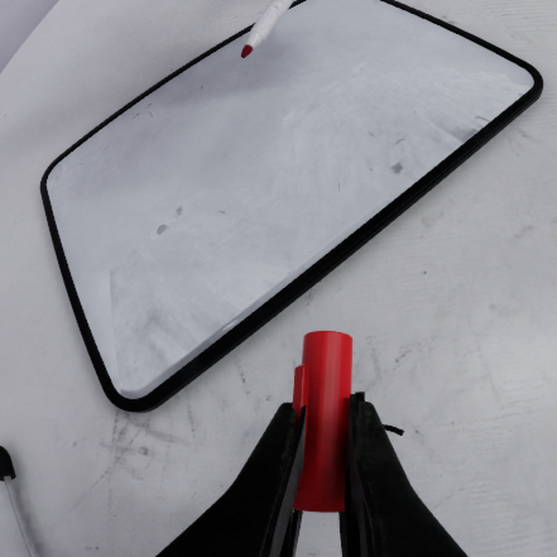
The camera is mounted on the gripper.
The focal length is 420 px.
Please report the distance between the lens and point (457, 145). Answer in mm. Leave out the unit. 193
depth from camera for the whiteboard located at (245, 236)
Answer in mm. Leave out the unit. 206
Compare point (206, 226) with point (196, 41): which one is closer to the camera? point (206, 226)
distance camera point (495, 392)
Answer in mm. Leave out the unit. 147
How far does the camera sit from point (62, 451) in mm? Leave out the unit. 189
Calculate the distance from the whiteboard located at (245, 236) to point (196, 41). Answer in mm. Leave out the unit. 220
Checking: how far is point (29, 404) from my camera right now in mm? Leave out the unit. 206
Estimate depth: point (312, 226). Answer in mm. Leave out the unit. 198
